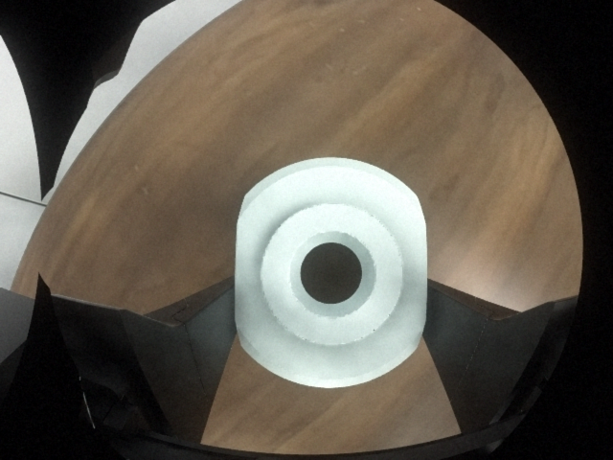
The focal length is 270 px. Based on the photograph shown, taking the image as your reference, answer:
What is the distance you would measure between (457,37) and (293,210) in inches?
9.88

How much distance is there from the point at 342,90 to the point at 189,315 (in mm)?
184

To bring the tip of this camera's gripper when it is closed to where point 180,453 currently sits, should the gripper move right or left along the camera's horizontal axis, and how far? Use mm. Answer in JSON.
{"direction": "left", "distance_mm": 32}

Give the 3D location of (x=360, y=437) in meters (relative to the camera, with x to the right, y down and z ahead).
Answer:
(0.038, 0.145, 0.148)

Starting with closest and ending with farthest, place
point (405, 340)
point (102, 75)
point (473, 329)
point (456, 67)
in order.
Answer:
1. point (102, 75)
2. point (473, 329)
3. point (405, 340)
4. point (456, 67)

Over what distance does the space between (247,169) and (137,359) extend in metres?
0.154

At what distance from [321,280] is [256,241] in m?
0.079

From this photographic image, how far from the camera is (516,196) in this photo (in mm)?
162

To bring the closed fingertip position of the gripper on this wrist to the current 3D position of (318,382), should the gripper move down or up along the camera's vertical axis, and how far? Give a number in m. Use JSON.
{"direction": "down", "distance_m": 0.033}

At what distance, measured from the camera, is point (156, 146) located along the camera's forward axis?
0.191 meters

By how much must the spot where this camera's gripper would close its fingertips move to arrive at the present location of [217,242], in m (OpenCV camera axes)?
(-0.068, -0.017, 0.060)

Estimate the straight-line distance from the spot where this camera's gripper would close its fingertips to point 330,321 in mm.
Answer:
30

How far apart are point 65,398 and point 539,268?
243 millimetres

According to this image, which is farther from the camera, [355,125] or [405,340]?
[355,125]

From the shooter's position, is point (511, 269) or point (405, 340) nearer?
point (405, 340)

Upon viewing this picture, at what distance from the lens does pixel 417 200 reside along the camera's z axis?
0.331 feet

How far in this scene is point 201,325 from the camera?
0.071 metres

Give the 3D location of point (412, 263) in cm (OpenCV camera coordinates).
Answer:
(3.8, 1.2, 9.2)

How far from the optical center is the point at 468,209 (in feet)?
0.540

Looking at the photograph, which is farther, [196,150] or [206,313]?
[196,150]

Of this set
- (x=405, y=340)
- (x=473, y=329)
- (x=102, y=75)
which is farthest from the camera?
(x=405, y=340)

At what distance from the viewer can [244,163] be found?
0.182 m

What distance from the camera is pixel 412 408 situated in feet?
0.485

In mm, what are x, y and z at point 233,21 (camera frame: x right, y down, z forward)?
(-73, -209, 207)

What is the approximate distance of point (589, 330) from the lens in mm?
9

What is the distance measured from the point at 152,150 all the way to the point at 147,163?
1.1 cm

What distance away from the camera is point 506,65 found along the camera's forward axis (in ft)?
0.588
